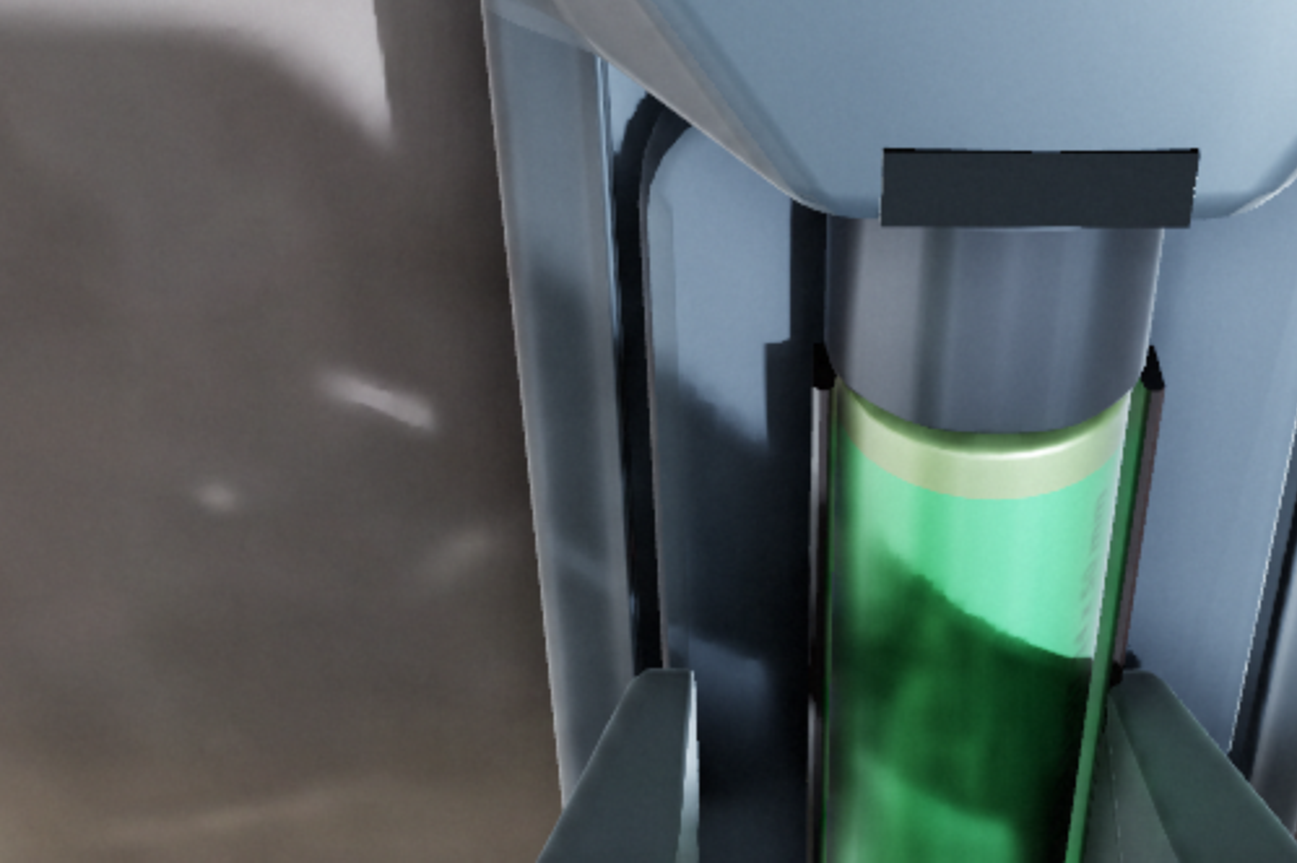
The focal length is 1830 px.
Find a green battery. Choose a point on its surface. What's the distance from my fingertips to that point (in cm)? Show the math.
Where the fingertips would meet: pixel (891, 741), depth ≈ 10.5 cm
Green battery: pixel (1027, 544), depth ≈ 8.6 cm
Ahead = object depth - fingertip depth = 8.6 - 10.5 = -1.9 cm
Right of the fingertips ≈ 0.5 cm
Down from the fingertips ≈ -1.5 cm
Straight-line distance = √(ahead² + right² + down²) = √((-1.9)² + 0.5² + (-1.5)²) = 2.5 cm
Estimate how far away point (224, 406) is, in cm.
11.5
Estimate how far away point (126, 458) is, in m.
0.12
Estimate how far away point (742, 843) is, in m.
0.11
